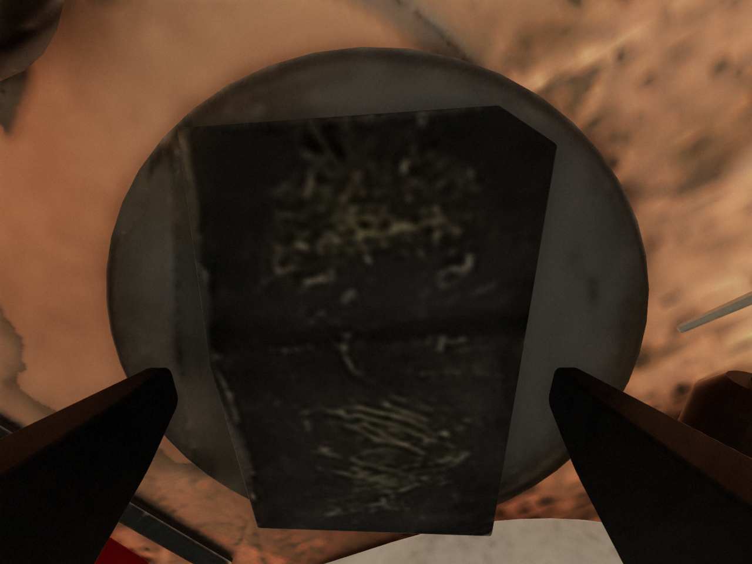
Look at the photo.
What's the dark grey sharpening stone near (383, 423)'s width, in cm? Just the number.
6.8
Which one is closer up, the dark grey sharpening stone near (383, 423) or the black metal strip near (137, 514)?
dark grey sharpening stone
